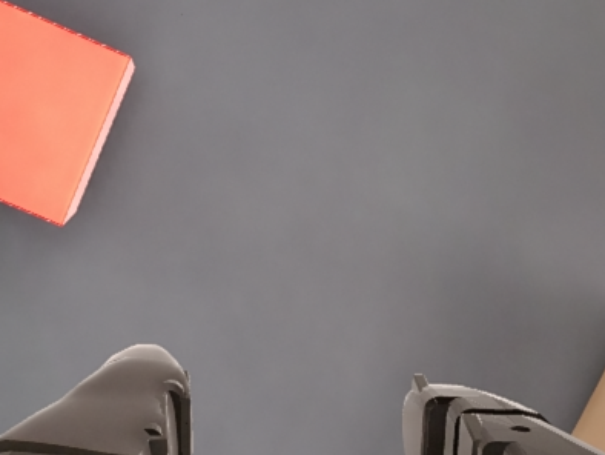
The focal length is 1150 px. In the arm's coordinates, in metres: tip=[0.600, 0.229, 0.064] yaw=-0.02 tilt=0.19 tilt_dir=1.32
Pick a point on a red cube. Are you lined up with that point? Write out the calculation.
Red cube: pixel (36, 102)
Where the gripper would land: (211, 264)
Gap right in the image ~ -0.030 m
Gap up in the image ~ 0.029 m
Image right, in the arm's axes = (cos(yaw), sin(yaw)) = (cos(-0.02), sin(-0.02)) = (1.000, -0.020)
Image up, in the arm's axes = (-sin(yaw), cos(yaw)) = (0.020, 1.000)
Move = gap right * image right + gap up * image up = -0.030 * (1.000, -0.020) + 0.029 * (0.020, 1.000) = (-0.029, 0.030) m
Goal = tip + move = (0.600, 0.229) + (-0.029, 0.030) = (0.571, 0.259) m
Distance to move = sqrt((-0.029)**2 + 0.030**2) = 0.042 m
Lined up (within 0.02 m)? 0.042 >= 0.02, so no
